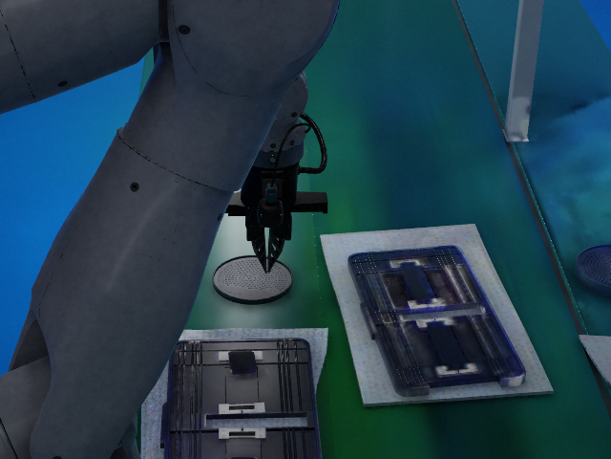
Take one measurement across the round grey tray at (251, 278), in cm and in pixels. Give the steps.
True size ~ 10.1 cm
Edges: (211, 280), (293, 280)
Size in the image = 293 - 211 = 82 px
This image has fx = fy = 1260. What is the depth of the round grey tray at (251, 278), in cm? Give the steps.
Distance = focal length * true size / size in the image = 1260 * 10.1 / 82 = 155.2 cm
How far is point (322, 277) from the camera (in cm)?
159.7
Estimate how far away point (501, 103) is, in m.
2.026
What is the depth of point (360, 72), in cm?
212.5
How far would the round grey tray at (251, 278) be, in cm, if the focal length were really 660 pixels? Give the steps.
Distance = focal length * true size / size in the image = 660 * 10.1 / 82 = 81.3 cm
